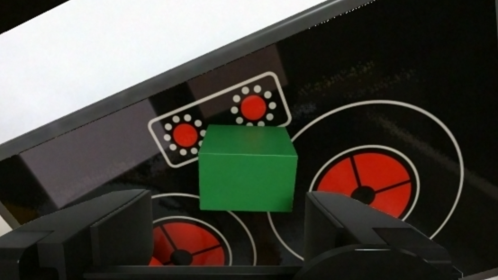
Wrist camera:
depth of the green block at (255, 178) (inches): 5
